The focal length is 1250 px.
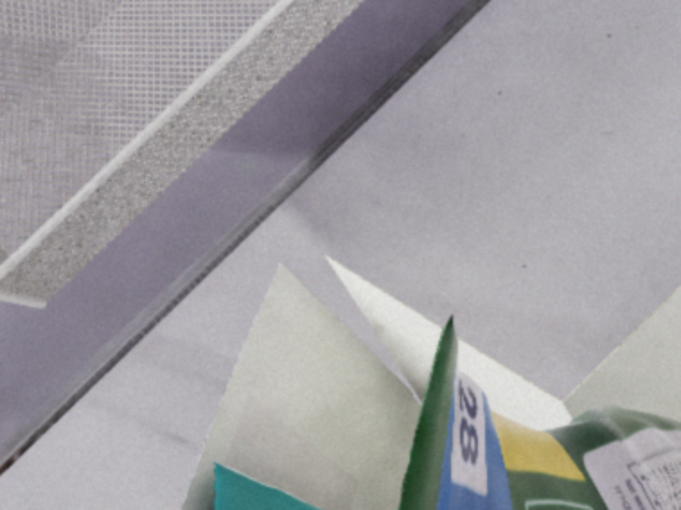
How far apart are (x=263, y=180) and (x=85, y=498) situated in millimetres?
196

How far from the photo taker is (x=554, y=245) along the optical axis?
1.747ft

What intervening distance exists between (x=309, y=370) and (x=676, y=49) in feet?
1.197

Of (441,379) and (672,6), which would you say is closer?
(441,379)

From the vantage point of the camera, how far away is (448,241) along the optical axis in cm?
55.8

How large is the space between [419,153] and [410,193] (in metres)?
0.022

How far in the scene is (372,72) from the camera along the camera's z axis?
673 mm

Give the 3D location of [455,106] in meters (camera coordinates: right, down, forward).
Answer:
(0.055, -0.070, 0.594)

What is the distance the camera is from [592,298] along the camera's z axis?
0.512m

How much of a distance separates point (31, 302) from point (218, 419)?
9.32 inches

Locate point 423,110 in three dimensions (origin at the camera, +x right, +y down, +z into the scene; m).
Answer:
(0.040, -0.069, 0.602)

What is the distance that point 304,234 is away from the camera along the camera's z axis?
1.960ft

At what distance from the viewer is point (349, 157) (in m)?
0.609

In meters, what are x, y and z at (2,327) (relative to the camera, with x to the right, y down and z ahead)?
(-0.172, 0.037, 0.638)

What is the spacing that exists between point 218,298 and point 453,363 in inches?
20.60

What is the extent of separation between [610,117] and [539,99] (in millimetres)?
37

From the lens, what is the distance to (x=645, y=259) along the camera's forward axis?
510mm

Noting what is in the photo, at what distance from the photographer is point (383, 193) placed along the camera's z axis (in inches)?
23.16

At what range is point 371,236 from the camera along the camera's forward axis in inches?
22.80
